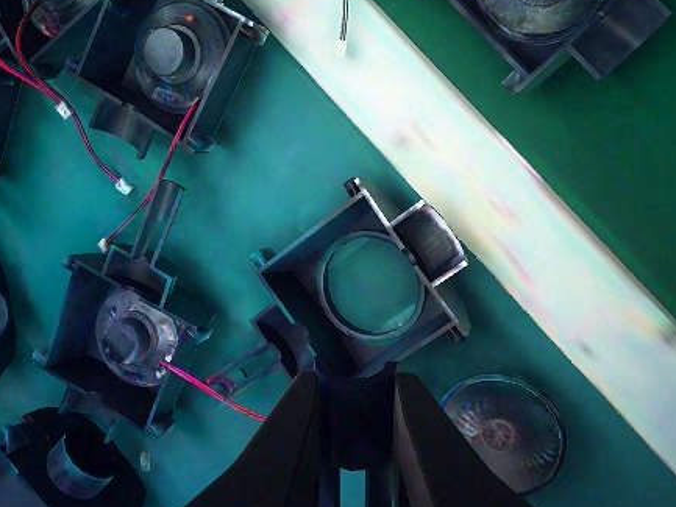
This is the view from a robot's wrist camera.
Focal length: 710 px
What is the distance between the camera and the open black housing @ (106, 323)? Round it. approx. 32cm
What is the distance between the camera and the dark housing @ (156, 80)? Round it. approx. 30cm
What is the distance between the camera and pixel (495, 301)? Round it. approx. 28cm
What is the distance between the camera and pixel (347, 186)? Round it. approx. 26cm
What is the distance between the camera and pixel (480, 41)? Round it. approx. 27cm
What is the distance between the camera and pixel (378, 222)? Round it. approx. 29cm
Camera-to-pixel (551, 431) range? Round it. approx. 26cm
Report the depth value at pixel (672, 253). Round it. approx. 26cm
